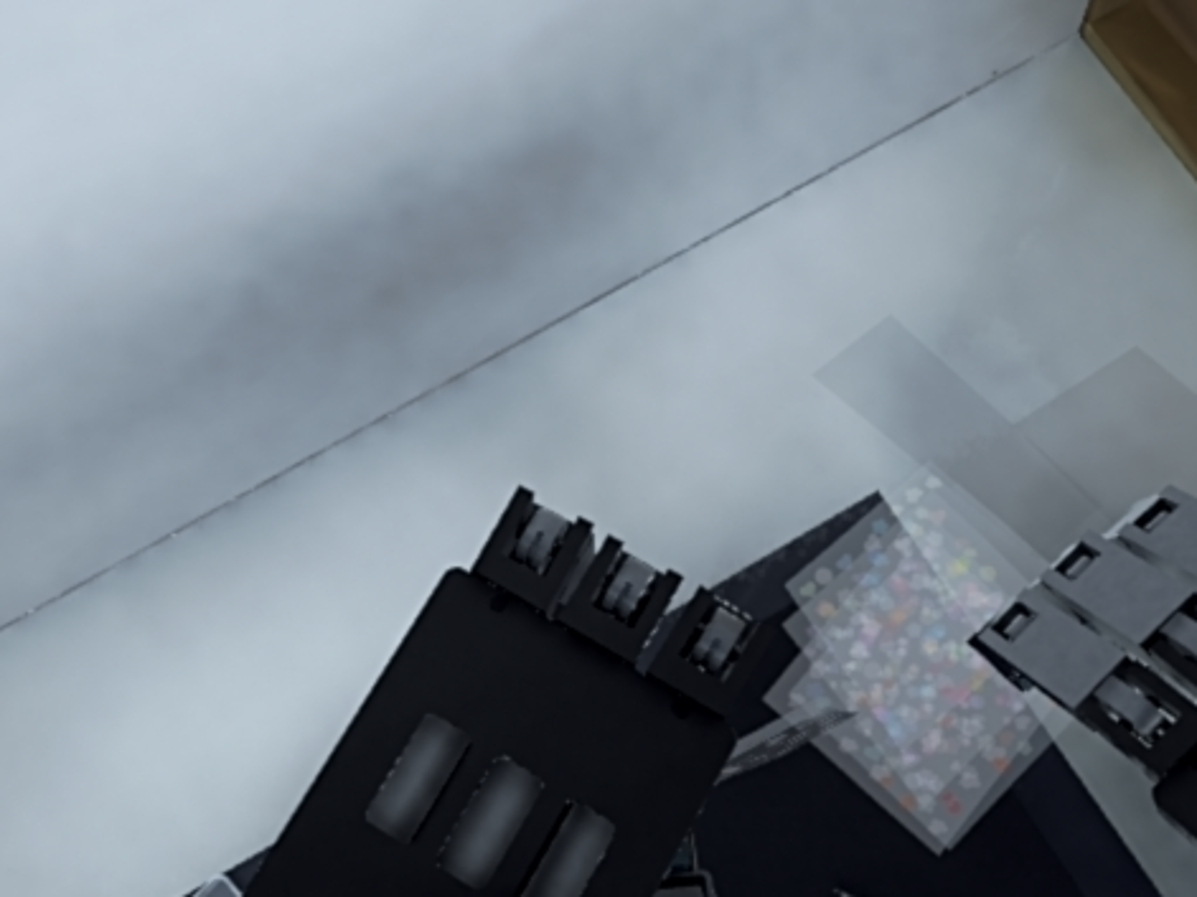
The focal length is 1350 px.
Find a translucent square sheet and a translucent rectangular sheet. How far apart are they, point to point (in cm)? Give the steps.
Translucent square sheet: at (1129, 458), depth ≈ 61.9 cm
Translucent rectangular sheet: at (954, 415), depth ≈ 64.0 cm
Difference in the image plane ≈ 7.6 cm
Depth difference = 64.0 − 61.9 = 2.1 cm
Straight-line distance = √(difference in the image plane² + depth difference²) = √(7.6² + 2.1²) = 7.9 cm
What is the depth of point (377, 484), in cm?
68.5
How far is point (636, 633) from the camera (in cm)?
40.0
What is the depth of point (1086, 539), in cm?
51.5
